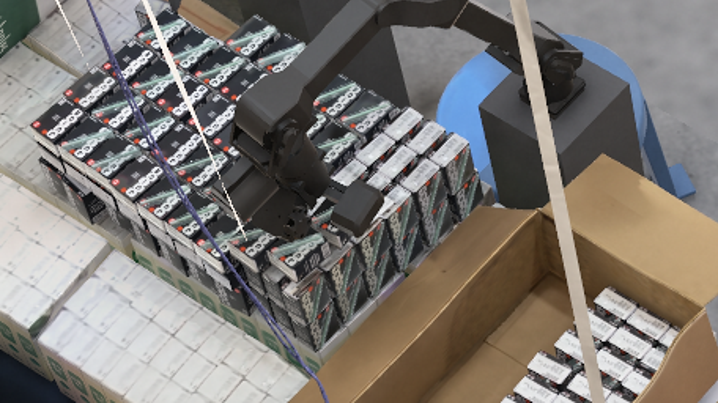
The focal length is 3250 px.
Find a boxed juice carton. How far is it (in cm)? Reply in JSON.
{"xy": [649, 326], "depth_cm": 396.9}
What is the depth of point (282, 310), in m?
4.060
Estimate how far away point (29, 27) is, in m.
4.473
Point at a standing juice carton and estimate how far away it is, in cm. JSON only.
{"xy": [458, 169], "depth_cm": 410.7}
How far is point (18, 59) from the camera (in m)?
4.454
